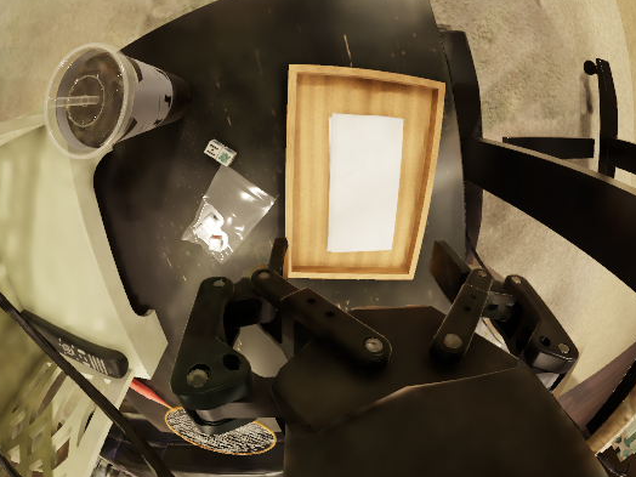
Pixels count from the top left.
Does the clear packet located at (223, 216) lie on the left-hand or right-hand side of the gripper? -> Left
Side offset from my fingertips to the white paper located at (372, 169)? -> 1.6 inches right
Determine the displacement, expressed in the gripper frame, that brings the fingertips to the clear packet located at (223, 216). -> 5.2 inches left, then 1.6 inches down, then 6.1 inches forward
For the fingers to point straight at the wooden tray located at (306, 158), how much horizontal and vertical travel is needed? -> 1.3 inches left, then 1.0 inches up
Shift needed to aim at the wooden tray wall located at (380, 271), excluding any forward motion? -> 2.5 inches right, then 4.6 inches down
